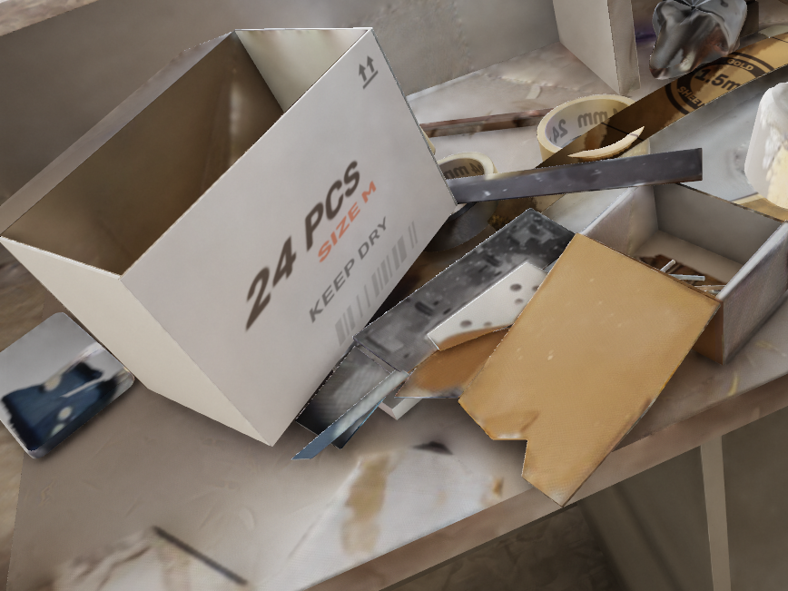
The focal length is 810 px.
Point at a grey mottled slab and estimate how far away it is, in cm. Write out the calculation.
Pixel: (402, 360)
Edge pixels: (400, 301), (465, 391)
Size in pixels = √((465 - 400)² + (391 - 301)²) = 111 px
Actual size ≈ 8.4 cm
Distance = focal length × actual size / size in pixels = 810 × 8.4 / 111 = 61.3 cm
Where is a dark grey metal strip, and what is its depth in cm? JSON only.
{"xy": [680, 164], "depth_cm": 63.0}
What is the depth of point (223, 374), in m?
0.54
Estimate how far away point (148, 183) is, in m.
0.65
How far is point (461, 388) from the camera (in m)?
0.57
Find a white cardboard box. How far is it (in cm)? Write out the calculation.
Pixel: (294, 208)
Edge pixels: (110, 352), (392, 68)
Size in pixels = √((392 - 110)² + (352 - 68)²) = 400 px
Actual size ≈ 29.6 cm
Distance = focal length × actual size / size in pixels = 810 × 29.6 / 400 = 59.9 cm
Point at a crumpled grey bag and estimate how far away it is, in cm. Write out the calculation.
Pixel: (688, 25)
Edge pixels: (655, 33), (739, 39)
Size in pixels = √((739 - 655)² + (39 - 33)²) = 84 px
Actual size ≈ 8.7 cm
Distance = focal length × actual size / size in pixels = 810 × 8.7 / 84 = 83.9 cm
